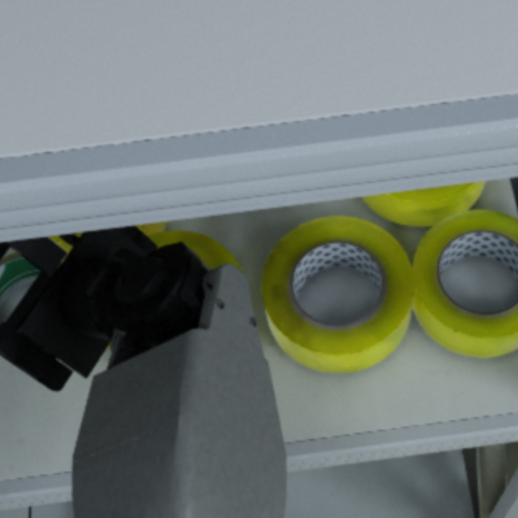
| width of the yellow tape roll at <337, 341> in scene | 13.0 cm |
